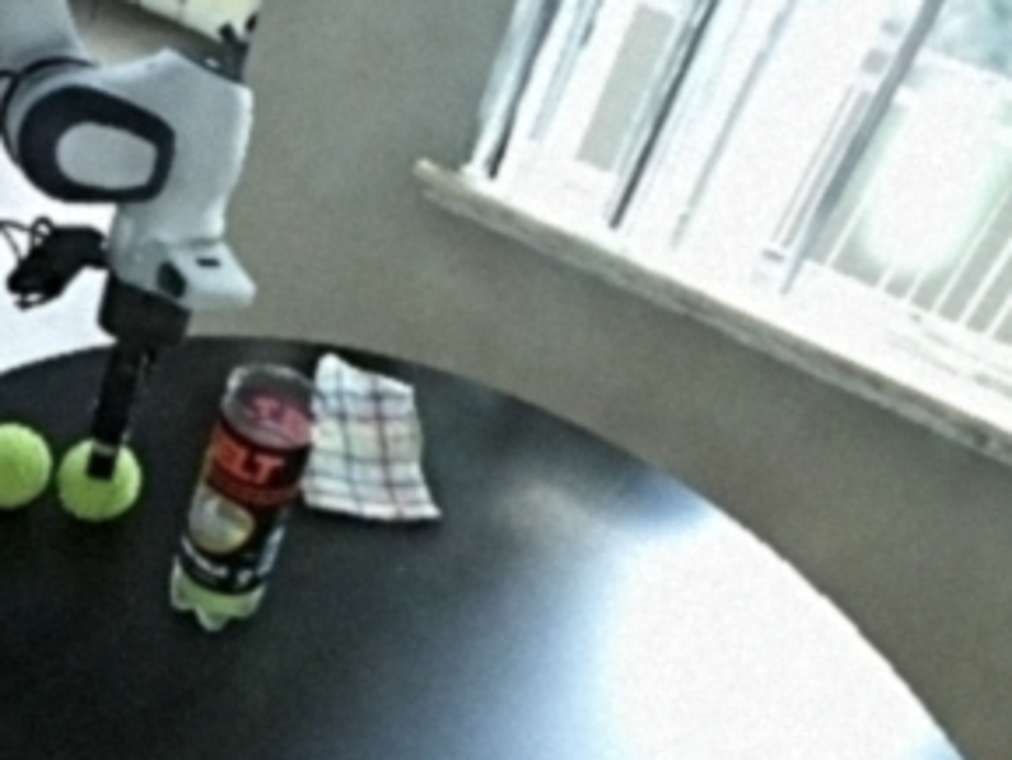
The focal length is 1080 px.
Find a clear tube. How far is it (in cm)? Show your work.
Pixel: (253, 488)
Opposite edges: (199, 616), (287, 367)
Span in the image = sqrt((287 - 199)^2 + (616 - 367)^2) = 264 px
Physical span ≈ 20.9 cm
Distance from the camera = focal length * physical span / span in the image = 1080 * 20.9 / 264 = 85.5 cm
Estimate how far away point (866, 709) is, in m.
1.030
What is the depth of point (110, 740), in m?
0.755
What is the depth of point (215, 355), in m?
1.225
